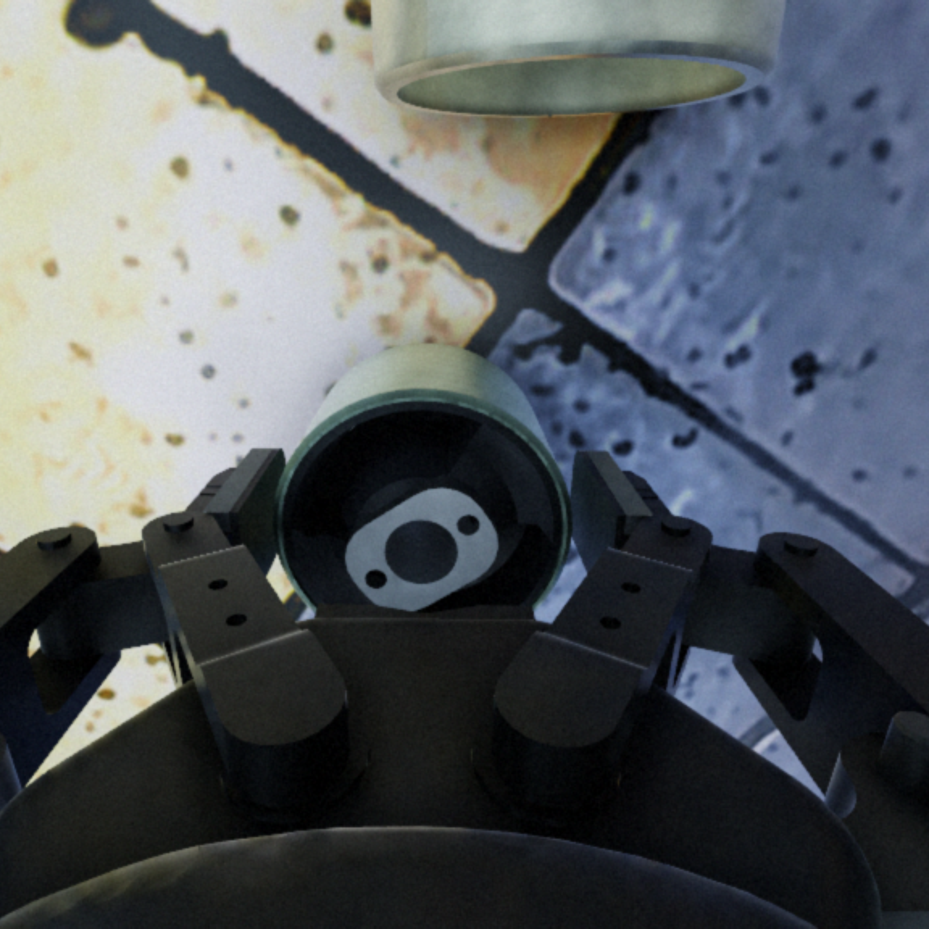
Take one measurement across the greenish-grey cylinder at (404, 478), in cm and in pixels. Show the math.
Actual size ~ 5.6 cm
Edge pixels: (280, 478), (562, 478)
Apparent size = 562 - 280 = 282 px
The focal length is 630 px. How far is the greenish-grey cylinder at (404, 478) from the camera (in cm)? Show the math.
Depth = focal length * actual size / apparent size = 630 * 5.6 / 282 = 12.5 cm
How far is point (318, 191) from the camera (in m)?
0.15
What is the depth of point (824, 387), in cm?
17.2
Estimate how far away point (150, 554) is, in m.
0.10
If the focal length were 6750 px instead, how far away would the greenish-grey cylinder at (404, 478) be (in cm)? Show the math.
Depth = focal length * actual size / apparent size = 6750 * 5.6 / 282 = 134.0 cm
